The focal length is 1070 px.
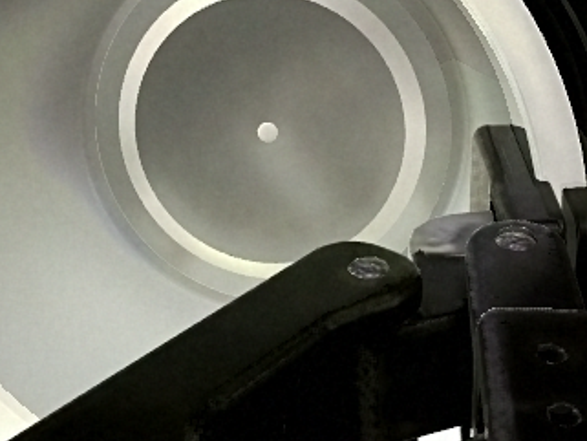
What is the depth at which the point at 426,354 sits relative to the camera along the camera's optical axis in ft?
0.396

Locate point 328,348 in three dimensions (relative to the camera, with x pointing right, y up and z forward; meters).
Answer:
(0.004, -0.013, 0.111)

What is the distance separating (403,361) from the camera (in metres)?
0.120

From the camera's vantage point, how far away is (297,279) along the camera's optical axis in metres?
0.118

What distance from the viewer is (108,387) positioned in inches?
3.97

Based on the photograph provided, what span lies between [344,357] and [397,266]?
0.46 inches

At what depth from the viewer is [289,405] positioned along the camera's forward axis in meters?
0.122

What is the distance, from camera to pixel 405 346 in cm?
11.9

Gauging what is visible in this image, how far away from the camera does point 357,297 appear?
0.114 metres

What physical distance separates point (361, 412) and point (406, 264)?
1.8cm

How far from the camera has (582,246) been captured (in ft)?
0.440

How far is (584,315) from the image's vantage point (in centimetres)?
10.2

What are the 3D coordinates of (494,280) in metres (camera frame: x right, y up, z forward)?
(0.022, -0.007, 0.116)

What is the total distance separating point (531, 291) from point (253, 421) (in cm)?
3.3

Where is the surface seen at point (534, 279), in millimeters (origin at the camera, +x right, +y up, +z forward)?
(26, -6, 116)
